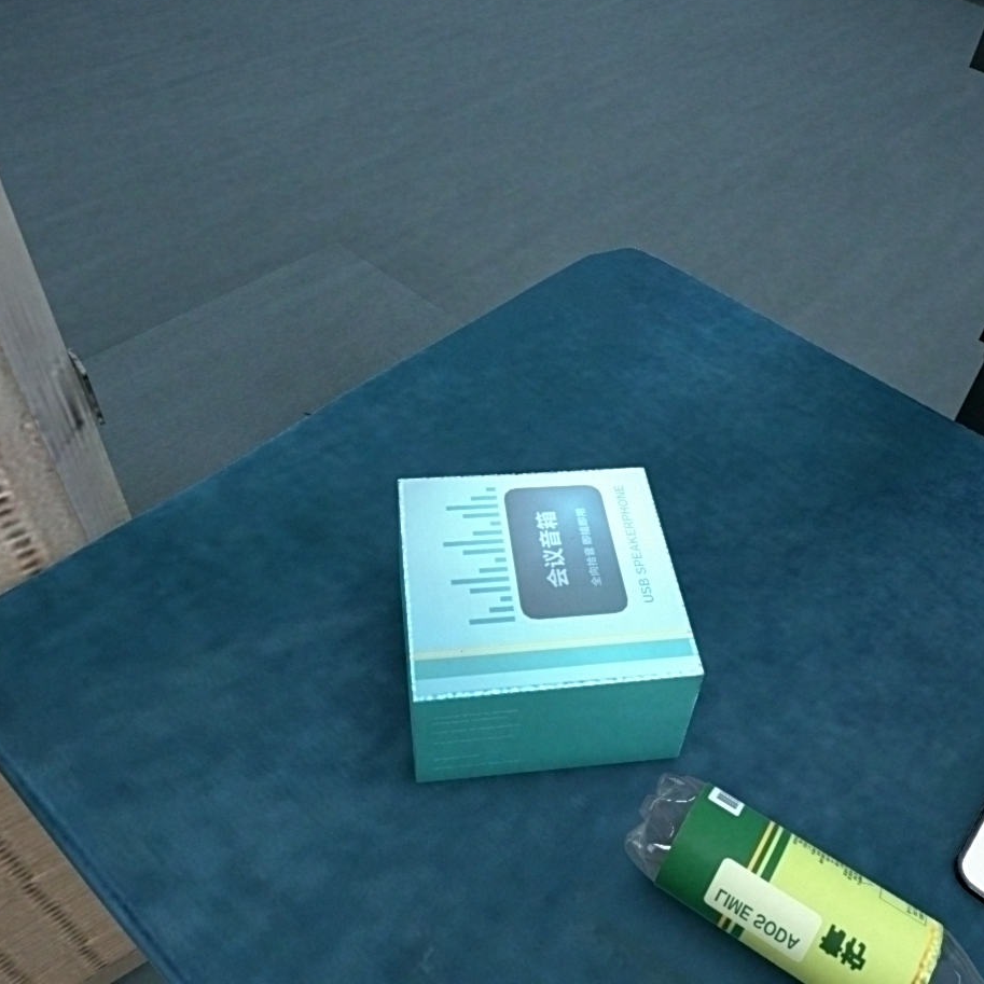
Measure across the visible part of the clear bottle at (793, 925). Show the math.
Real size ≈ 6.0 cm
Opposite edges: (771, 962), (834, 859)
Size in pixels = √((834 - 771)² + (962 - 859)²) = 121 px
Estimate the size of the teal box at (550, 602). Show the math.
Real size ≈ 18.1 cm
Opposite edges: (540, 471), (563, 768)
Size in pixels = √((563 - 540)² + (768 - 471)²) = 298 px
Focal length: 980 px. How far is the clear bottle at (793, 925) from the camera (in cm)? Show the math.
Depth = focal length × real size / size in pixels = 980 × 6.0 / 121 = 48.6 cm
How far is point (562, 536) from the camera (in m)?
0.589
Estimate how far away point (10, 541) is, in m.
0.676
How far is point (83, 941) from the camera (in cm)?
103.9
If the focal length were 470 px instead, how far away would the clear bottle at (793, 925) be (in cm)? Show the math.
Depth = focal length × real size / size in pixels = 470 × 6.0 / 121 = 23.3 cm
